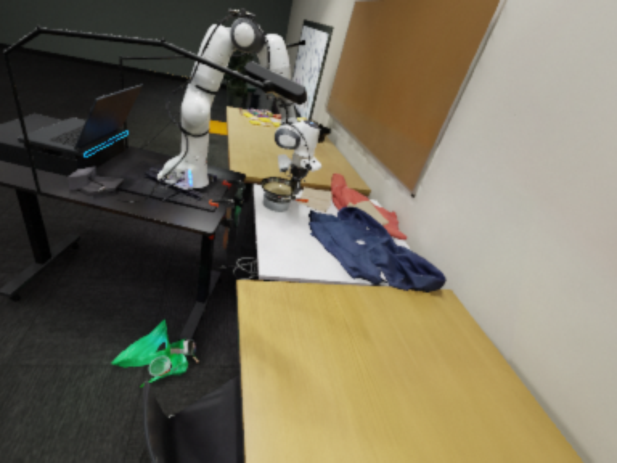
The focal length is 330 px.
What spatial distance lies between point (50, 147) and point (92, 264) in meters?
0.968

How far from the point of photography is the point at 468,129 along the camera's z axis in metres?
1.442

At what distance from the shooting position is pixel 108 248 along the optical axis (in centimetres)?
209.6

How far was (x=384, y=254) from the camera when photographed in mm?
1422

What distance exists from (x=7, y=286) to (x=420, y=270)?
2.038 m

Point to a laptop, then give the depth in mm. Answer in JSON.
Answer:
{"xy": [69, 134], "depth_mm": 1333}

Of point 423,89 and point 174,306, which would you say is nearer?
point 423,89

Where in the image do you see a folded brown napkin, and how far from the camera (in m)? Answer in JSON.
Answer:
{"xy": [323, 198], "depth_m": 1.866}

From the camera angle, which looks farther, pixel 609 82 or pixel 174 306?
pixel 174 306

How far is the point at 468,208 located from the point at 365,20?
1827 millimetres

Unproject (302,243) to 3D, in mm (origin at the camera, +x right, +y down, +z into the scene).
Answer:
(-32, 55, 1468)

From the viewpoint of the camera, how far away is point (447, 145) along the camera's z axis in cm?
155.6

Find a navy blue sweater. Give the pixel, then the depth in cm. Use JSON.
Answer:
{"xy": [376, 266], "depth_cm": 140.9}

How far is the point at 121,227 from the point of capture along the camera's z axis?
90.71 inches

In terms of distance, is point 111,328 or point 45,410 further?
point 111,328

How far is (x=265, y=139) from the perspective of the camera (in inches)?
95.78

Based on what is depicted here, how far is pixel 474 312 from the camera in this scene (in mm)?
1321

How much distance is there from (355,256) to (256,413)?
76.3cm

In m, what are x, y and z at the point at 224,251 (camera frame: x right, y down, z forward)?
(-0.636, 0.151, 2.374)

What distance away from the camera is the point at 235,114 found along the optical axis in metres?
2.776
